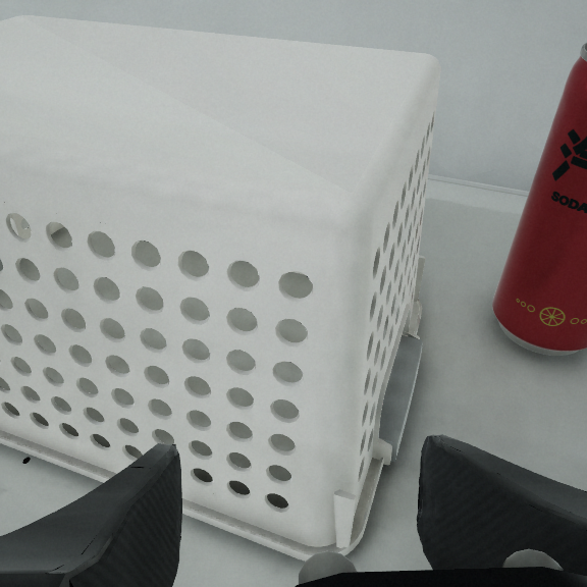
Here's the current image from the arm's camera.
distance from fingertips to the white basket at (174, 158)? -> 95 millimetres
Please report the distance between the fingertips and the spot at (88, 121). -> 131 millimetres
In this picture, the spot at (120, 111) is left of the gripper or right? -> left
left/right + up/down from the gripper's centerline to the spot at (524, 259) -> right by 127 millimetres / up by 34 millimetres
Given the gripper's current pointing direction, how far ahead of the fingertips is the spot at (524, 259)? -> 169 millimetres
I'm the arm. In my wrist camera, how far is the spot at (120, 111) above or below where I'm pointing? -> up by 92 millimetres
